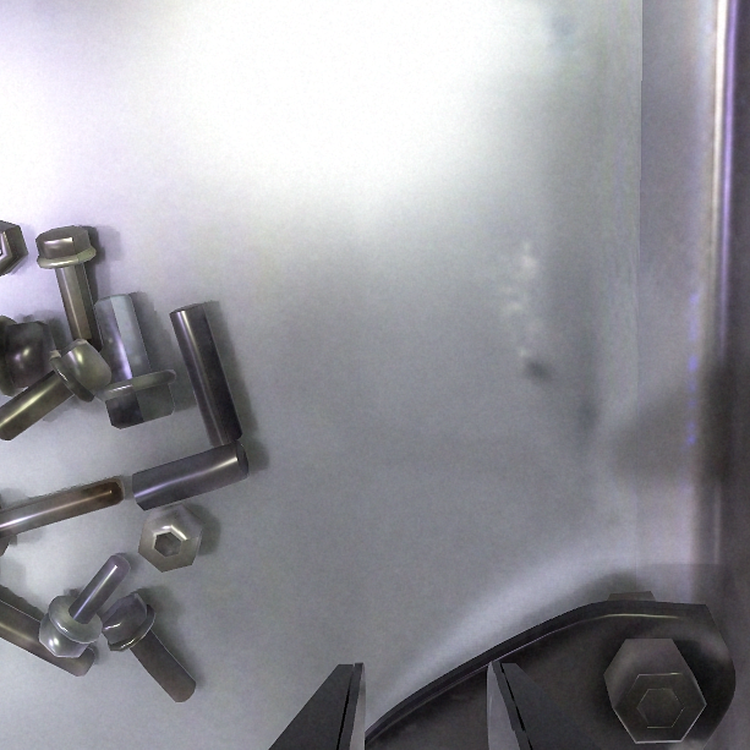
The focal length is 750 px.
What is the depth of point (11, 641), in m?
0.109
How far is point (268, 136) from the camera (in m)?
0.101
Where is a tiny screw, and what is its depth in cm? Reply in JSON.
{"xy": [85, 371], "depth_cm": 9.7}
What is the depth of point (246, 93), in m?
0.100
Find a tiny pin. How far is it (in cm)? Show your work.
Position in the image: (215, 390)
Edge pixels: (185, 306), (228, 443)
Size in the image = √((228 - 185)² + (443 - 306)²) = 144 px
Real size ≈ 2.0 cm
Depth = focal length · real size / size in the image = 750 · 2.0 / 144 = 10.4 cm
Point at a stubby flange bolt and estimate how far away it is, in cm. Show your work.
Position in the image: (131, 401)
Edge pixels: (135, 313), (135, 425)
Size in the image = 425 - 313 = 112 px
Real size ≈ 1.5 cm
Depth = focal length · real size / size in the image = 750 · 1.5 / 112 = 10.0 cm
